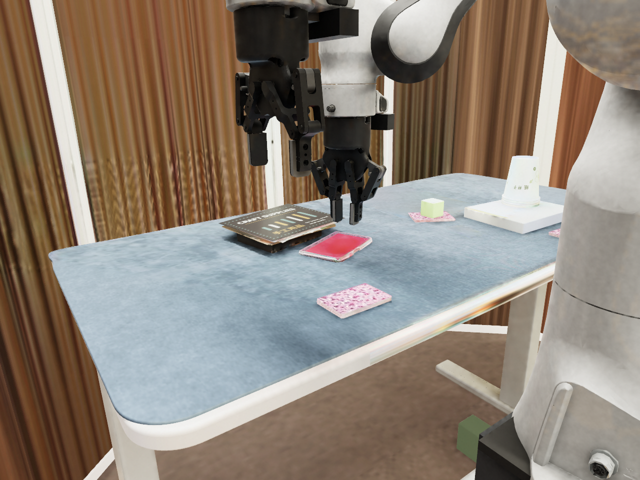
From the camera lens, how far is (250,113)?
0.514m

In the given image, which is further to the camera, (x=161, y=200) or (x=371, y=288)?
(x=161, y=200)

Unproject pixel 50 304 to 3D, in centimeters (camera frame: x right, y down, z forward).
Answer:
(-61.8, 14.9, 107.0)

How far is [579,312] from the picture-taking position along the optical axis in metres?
0.323

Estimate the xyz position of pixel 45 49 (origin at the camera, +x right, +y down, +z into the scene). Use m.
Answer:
(-0.592, -0.411, 1.007)

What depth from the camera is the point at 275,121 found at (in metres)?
1.372

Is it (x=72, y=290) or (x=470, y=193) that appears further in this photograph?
(x=470, y=193)

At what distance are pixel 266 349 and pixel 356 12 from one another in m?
0.375

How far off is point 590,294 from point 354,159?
467 mm

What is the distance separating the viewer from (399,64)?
585 mm

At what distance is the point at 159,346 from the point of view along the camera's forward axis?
1.785 feet

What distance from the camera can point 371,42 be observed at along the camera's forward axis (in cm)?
60.0

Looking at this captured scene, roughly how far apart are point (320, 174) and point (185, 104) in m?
0.619

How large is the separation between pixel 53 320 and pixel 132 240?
34.1cm

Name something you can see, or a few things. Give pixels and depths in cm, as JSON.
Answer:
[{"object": "black packaging card", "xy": [305, 220], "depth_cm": 91.8}, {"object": "white book", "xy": [503, 213], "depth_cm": 96.6}, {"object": "white paper cups", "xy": [527, 168], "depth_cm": 98.8}]

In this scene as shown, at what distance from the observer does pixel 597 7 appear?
8.36 inches

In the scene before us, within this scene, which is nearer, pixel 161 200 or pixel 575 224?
pixel 575 224

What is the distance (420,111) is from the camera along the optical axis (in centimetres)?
169.1
